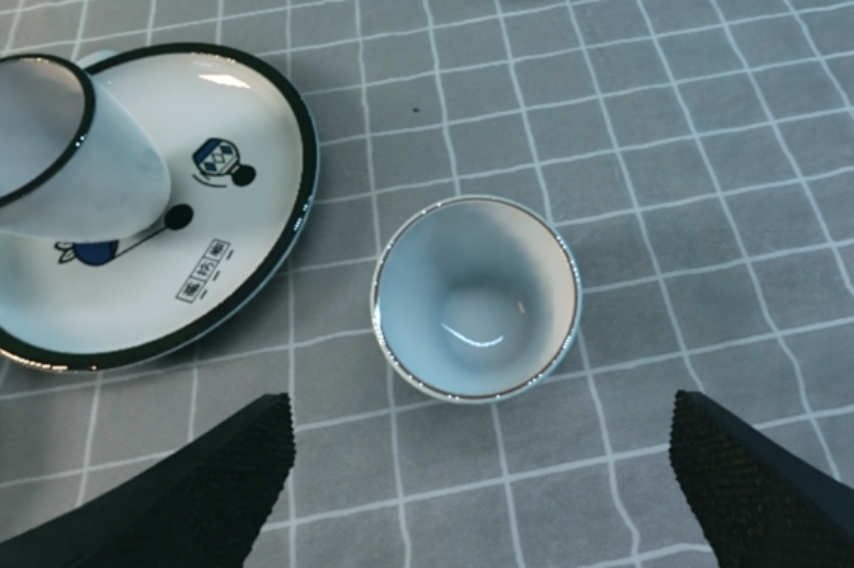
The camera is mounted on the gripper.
I'd like to know the width of the cup located at (469, 269). No need to be exact.
0.07 m

Estimate the real-world distance between the cup located at (469, 269) and the white cup located at (9, 112). No need to be exact.
0.22 m

How far is the white cup located at (9, 112) from where the picture was taken? No need to be exact.
0.21 m

